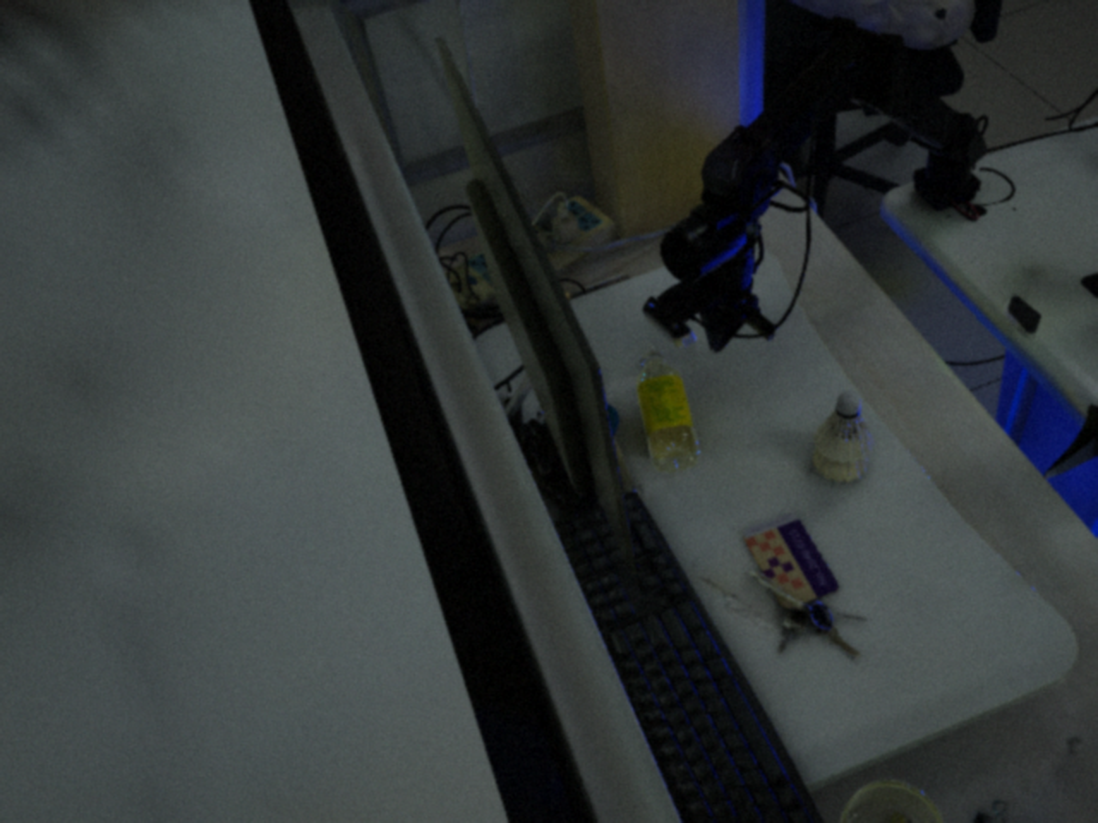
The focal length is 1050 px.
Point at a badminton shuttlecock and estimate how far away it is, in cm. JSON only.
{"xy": [860, 446], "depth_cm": 114.7}
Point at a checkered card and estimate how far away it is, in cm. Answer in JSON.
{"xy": [798, 558], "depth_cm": 112.2}
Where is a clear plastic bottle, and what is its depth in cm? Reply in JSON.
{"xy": [680, 450], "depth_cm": 119.7}
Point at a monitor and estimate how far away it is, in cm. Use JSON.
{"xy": [542, 302], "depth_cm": 98.6}
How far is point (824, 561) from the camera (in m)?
1.11
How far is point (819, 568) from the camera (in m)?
1.11
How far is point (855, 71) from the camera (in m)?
1.15
